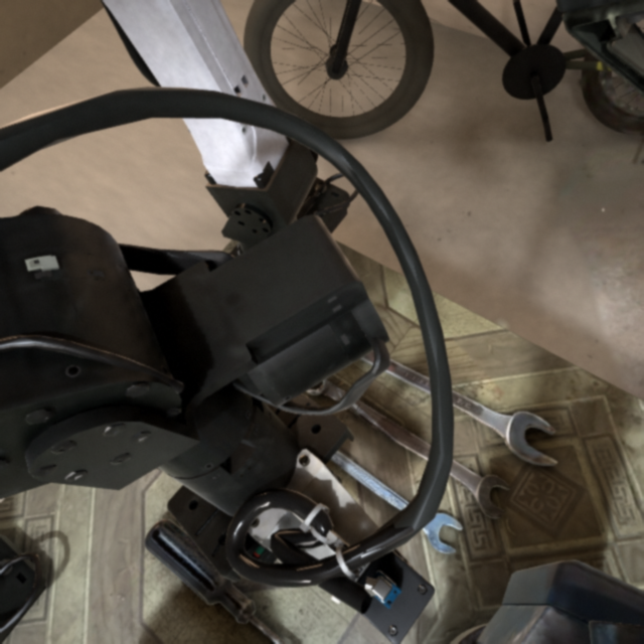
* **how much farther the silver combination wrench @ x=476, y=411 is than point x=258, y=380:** 256mm
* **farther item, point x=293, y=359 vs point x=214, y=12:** Point x=214, y=12
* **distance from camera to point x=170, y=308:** 206mm
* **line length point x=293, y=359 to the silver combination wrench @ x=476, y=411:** 304mm
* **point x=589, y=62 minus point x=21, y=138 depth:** 1206mm
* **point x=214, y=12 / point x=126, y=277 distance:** 230mm
